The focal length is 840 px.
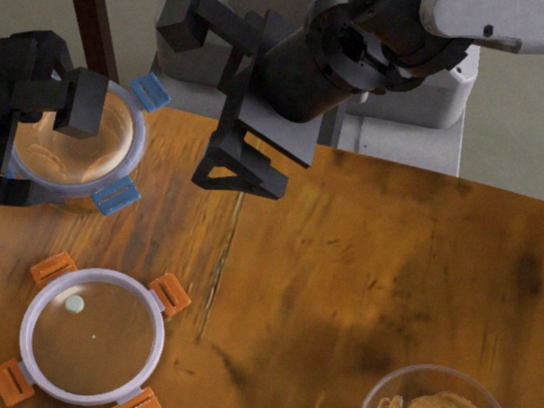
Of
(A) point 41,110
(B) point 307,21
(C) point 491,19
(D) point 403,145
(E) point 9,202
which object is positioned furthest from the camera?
(D) point 403,145

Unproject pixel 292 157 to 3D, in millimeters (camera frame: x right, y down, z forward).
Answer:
(14, -32, 583)

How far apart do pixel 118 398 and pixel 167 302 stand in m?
0.09

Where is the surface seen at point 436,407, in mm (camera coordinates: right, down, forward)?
(126, 155, 635)

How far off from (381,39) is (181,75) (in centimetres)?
83.6

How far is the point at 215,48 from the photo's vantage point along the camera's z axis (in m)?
1.24

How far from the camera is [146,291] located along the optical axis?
70.9 cm

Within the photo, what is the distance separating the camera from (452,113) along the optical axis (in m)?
1.28

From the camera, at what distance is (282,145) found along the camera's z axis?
1.893 feet

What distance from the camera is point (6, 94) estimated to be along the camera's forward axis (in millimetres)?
601

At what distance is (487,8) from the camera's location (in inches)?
18.80

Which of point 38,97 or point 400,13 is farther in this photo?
point 38,97

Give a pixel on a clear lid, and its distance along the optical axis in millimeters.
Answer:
(77, 340), 692 millimeters

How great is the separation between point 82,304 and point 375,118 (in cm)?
71.8

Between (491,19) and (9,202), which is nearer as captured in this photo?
(491,19)

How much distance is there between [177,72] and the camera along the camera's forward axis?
130.8 cm

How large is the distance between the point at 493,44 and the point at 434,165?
2.499 ft

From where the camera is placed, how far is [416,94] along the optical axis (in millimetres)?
1244
